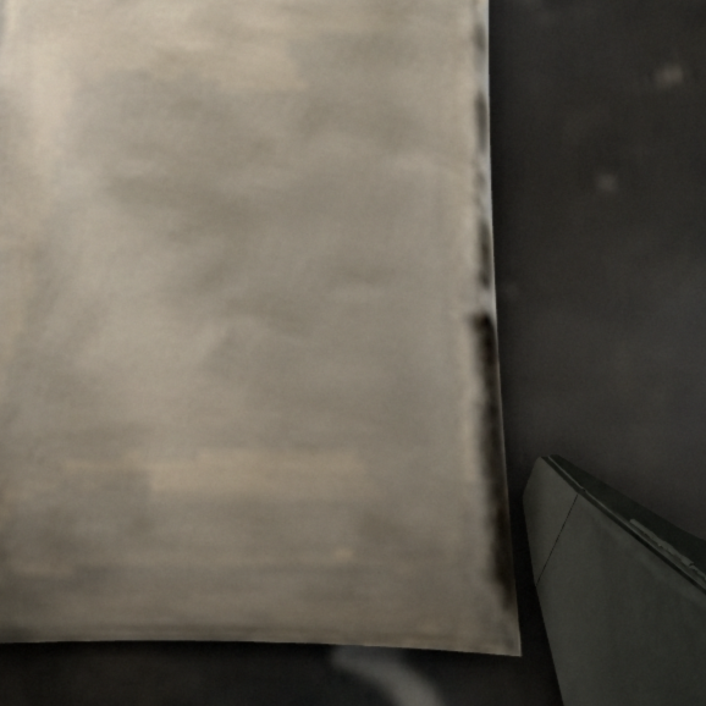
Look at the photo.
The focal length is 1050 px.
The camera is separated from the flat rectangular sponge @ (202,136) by 15.9 centimeters.
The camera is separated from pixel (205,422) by 14.6 centimeters.
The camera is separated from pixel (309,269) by 15.4 centimeters.
